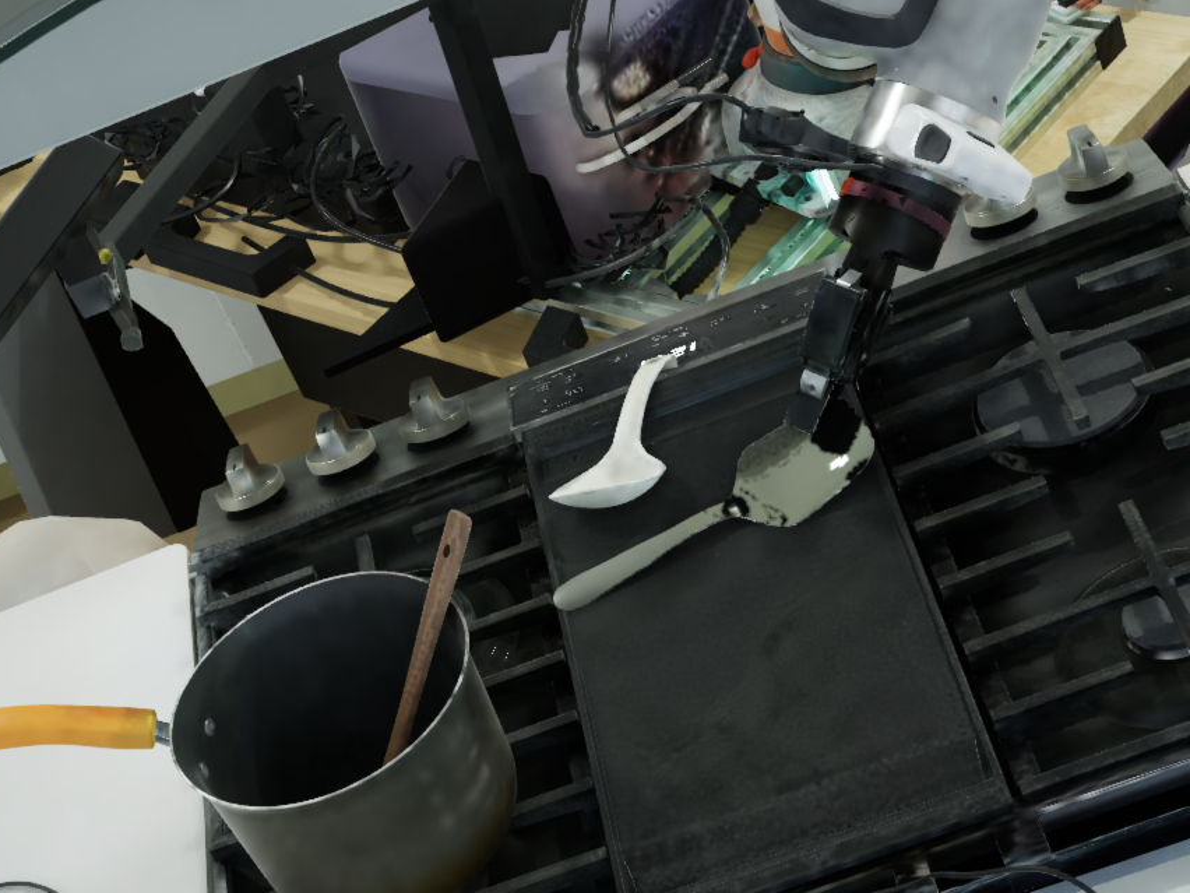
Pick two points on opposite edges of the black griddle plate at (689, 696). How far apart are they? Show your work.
Physical size ≈ 23.2 cm
Edges: (591, 763), (945, 626)
Apparent size = √((945 - 591)² + (763 - 626)²) = 380 px
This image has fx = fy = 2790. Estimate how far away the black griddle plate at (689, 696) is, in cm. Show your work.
Depth = focal length × physical size / apparent size = 2790 × 23.2 / 380 = 170.3 cm
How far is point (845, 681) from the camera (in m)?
1.691
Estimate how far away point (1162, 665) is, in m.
1.655
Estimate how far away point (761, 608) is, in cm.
176.7
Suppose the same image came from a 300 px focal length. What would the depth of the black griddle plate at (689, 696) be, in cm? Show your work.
Depth = focal length × physical size / apparent size = 300 × 23.2 / 380 = 18.3 cm
